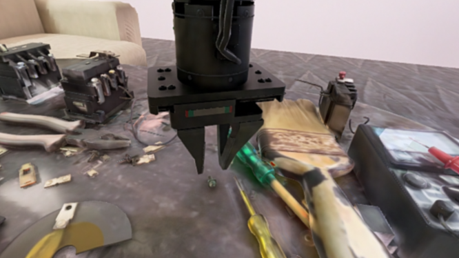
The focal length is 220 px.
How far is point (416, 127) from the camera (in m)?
0.363
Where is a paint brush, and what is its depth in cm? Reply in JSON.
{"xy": [288, 142], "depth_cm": 26.9}
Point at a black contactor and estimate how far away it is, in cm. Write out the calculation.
Position in the image: (33, 64)
Opposite edges: (16, 46), (34, 105)
Apparent span = sqrt((34 - 16)^2 + (105 - 46)^2) = 62 px
True span ≈ 10.6 cm
Distance = focal length * true span / apparent span = 220 * 10.6 / 62 = 37.6 cm
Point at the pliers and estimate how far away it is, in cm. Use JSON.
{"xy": [90, 136], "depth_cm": 28.6}
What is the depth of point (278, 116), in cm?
32.9
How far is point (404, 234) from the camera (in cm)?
17.8
